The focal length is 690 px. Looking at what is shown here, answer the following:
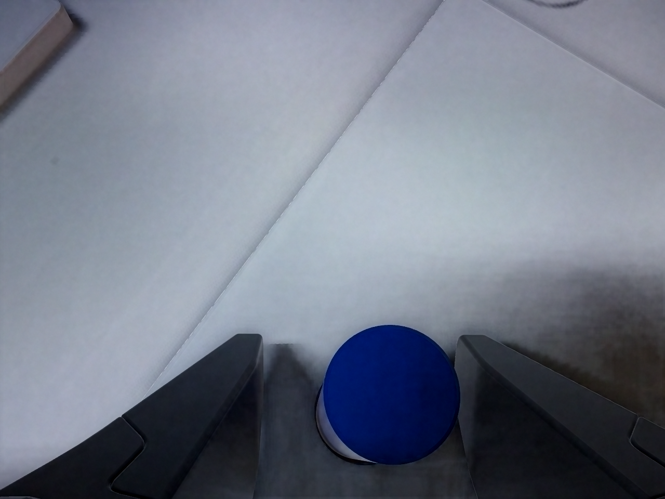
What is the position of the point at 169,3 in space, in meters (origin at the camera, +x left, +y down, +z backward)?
(0.036, -0.054, -0.152)

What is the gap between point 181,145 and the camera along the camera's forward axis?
142mm

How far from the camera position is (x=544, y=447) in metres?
0.076

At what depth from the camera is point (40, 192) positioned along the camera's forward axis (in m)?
0.138

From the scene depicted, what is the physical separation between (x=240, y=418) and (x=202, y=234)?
0.197 ft

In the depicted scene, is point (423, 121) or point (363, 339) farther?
point (423, 121)

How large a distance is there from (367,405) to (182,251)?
0.222 ft

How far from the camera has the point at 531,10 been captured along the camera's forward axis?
155mm

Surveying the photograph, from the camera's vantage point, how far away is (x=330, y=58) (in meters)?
0.149

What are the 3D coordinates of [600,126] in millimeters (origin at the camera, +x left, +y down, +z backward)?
(-51, -24, -132)

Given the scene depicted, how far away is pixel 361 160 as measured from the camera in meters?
0.128

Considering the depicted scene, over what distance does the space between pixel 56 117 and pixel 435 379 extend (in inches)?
4.03

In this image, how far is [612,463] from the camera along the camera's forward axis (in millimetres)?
64

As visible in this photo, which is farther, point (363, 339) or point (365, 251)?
point (365, 251)

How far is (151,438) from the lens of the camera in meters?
0.068

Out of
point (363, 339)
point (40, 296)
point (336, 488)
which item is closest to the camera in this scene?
point (363, 339)

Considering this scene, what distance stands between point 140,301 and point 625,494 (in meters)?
0.096
